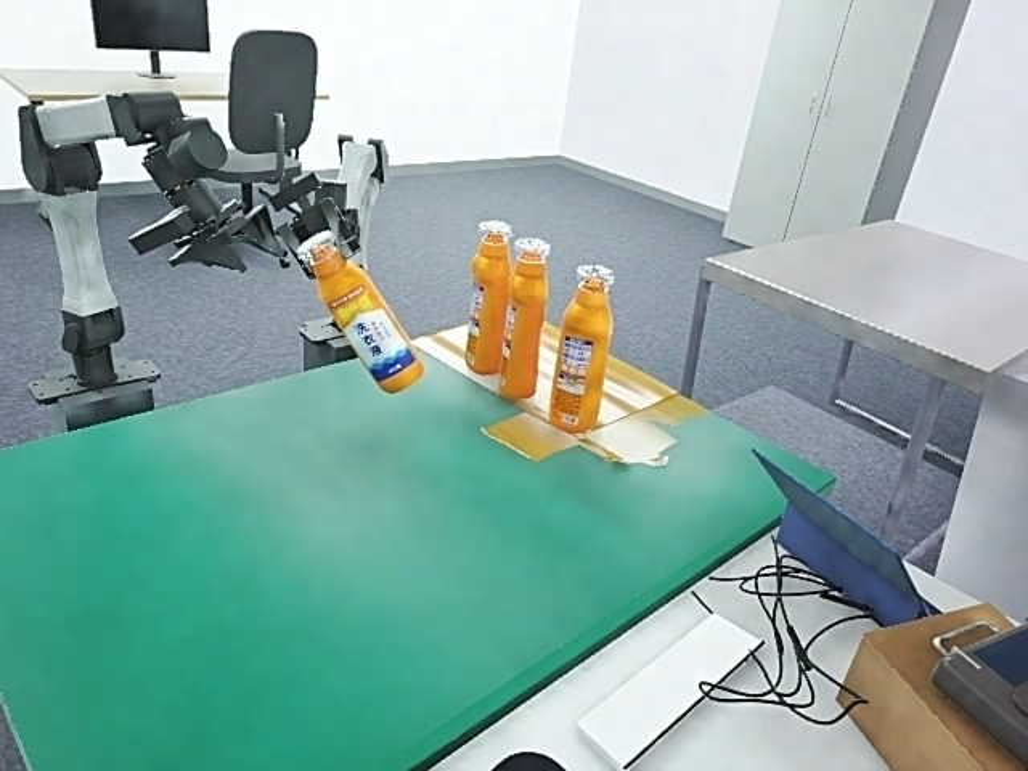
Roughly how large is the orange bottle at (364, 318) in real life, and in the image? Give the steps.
Actual size ≈ 25.8 cm
Edges: (327, 260), (408, 387)
Size in the image = sqrt((408 - 327)^2 + (387 - 260)^2) = 151 px
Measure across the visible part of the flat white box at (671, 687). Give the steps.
Actual size ≈ 7.1 cm
Edges: (650, 665), (692, 710)
Size in the image = sqrt((692 - 650)^2 + (710 - 665)^2) = 62 px
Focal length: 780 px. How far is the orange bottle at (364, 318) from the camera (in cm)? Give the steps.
Depth = focal length * actual size / size in the image = 780 * 25.8 / 151 = 133.3 cm
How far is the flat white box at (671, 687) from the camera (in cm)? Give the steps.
Depth = focal length * actual size / size in the image = 780 * 7.1 / 62 = 89.3 cm
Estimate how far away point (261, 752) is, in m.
0.775
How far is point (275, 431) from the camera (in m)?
1.288
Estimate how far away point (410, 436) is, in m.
1.322
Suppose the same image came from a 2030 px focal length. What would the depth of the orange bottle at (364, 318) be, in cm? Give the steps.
Depth = focal length * actual size / size in the image = 2030 * 25.8 / 151 = 346.8 cm
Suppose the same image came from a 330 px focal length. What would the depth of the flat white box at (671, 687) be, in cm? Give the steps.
Depth = focal length * actual size / size in the image = 330 * 7.1 / 62 = 37.8 cm
